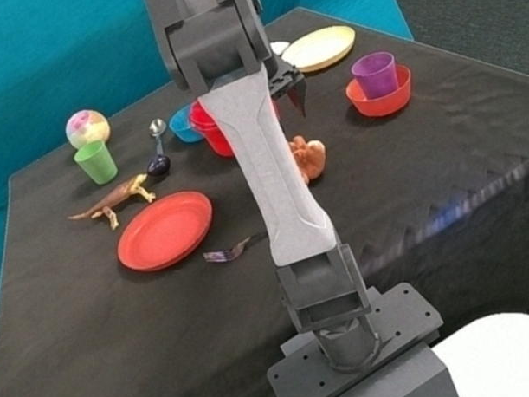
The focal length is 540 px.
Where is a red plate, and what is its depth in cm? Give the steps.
Pixel: (153, 245)
Edge pixels: (121, 261), (210, 202)
Apparent span = sqrt((210 - 121)**2 + (261 - 202)**2) = 107 px
Actual span ~ 18.5 cm
Distance = focal length * actual span / apparent span = 540 * 18.5 / 107 = 93.4 cm
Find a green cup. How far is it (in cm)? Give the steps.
Pixel: (100, 165)
Edge pixels: (86, 144), (105, 183)
Apparent span = sqrt((105 - 86)**2 + (183 - 144)**2) = 43 px
Actual span ~ 10.3 cm
Distance = focal length * actual span / apparent span = 540 * 10.3 / 43 = 129.3 cm
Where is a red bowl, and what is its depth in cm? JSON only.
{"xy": [400, 100], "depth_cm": 94.8}
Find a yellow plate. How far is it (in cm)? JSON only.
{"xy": [307, 54], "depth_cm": 131.1}
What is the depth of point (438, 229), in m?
0.713
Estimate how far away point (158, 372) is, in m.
0.718
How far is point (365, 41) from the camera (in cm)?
123.9
